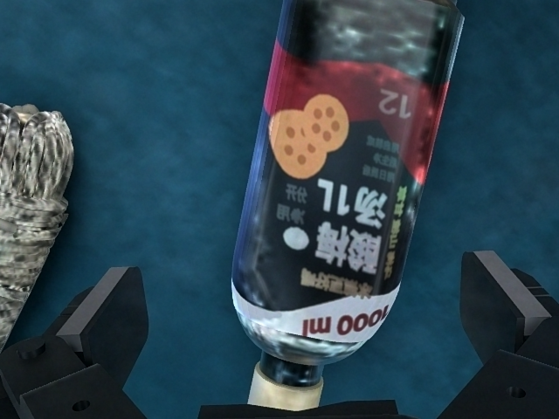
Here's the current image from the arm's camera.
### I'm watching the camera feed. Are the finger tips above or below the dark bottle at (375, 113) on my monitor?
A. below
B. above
A.

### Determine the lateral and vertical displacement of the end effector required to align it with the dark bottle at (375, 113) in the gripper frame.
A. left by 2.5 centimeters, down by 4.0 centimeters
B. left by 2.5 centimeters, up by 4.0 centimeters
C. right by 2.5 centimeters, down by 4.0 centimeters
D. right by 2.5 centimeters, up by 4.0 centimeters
D.

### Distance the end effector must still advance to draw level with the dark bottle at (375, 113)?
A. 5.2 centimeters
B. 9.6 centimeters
A.

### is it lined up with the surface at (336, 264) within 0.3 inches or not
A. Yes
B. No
B.

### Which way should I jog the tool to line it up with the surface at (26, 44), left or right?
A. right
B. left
B.

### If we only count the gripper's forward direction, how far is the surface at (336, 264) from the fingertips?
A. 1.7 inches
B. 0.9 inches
A.

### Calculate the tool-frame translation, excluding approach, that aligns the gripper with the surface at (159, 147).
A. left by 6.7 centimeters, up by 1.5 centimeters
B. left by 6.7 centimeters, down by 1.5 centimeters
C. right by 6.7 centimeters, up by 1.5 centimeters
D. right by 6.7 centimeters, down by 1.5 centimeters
A.

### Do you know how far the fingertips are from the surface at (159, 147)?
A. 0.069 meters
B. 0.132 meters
B.

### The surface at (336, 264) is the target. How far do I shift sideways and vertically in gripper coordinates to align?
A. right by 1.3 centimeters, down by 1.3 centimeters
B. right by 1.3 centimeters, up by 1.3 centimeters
A.

